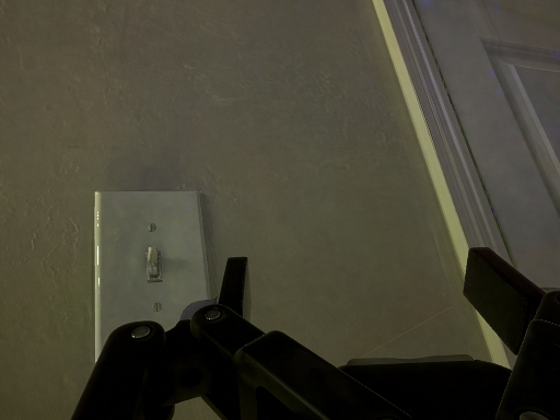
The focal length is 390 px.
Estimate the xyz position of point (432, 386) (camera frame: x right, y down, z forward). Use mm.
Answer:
(33, 38, 85)

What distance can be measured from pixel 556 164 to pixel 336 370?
0.574 meters

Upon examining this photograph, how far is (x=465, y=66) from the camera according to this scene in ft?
1.777

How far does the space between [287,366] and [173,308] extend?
0.224 m

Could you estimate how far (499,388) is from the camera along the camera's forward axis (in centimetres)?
8.4

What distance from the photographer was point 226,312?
109mm

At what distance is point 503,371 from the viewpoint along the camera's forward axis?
0.290 ft

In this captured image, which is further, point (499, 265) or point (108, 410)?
point (499, 265)

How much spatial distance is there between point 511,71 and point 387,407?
646 mm

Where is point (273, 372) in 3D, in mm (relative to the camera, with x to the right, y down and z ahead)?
(-1, 33, 81)

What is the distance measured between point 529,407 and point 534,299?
0.056 m

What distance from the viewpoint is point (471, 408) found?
0.080 meters

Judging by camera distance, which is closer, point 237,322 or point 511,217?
point 237,322

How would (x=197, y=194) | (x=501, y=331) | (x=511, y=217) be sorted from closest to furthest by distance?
(x=501, y=331), (x=197, y=194), (x=511, y=217)

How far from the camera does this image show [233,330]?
0.101 m

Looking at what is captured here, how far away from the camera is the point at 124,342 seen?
0.324ft

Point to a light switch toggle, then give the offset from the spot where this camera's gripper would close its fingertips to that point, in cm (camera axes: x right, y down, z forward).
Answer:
[151,256], offset (-12.4, 1.3, 11.9)

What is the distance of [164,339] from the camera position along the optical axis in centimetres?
10.3
